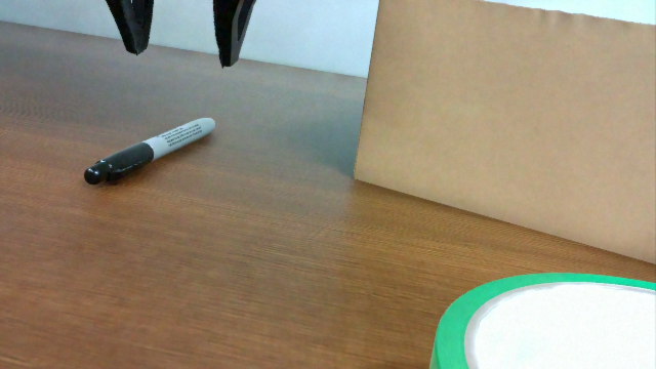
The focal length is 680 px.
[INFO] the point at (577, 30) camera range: 298 mm
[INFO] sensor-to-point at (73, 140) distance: 372 mm
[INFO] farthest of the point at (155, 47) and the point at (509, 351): the point at (155, 47)
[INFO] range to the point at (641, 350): 146 mm
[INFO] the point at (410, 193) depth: 355 mm
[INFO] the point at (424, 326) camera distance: 220 mm
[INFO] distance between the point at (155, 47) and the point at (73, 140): 425 mm
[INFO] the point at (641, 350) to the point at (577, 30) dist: 189 mm
